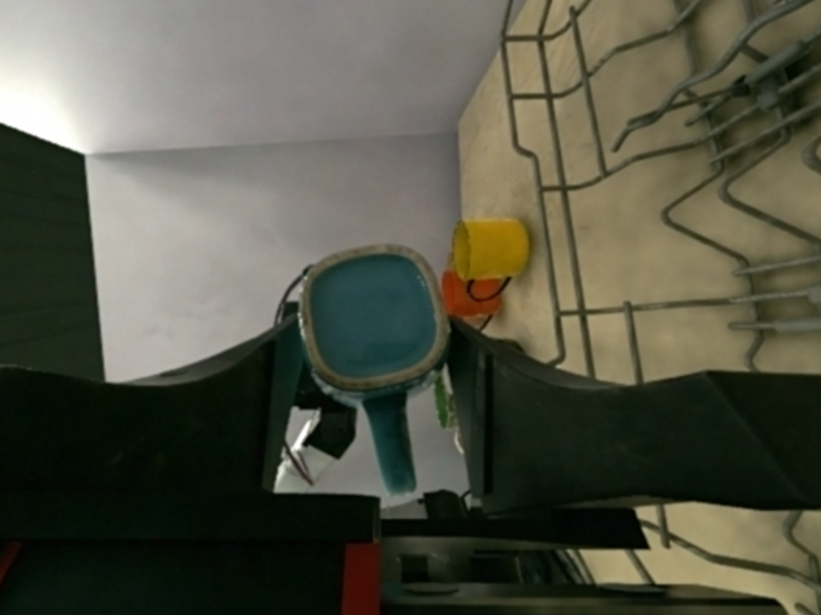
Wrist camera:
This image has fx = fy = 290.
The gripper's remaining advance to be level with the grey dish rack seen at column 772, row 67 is 99 mm.
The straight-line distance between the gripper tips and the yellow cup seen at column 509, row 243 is 321 mm.
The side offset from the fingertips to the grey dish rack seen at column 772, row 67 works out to 198 mm right.
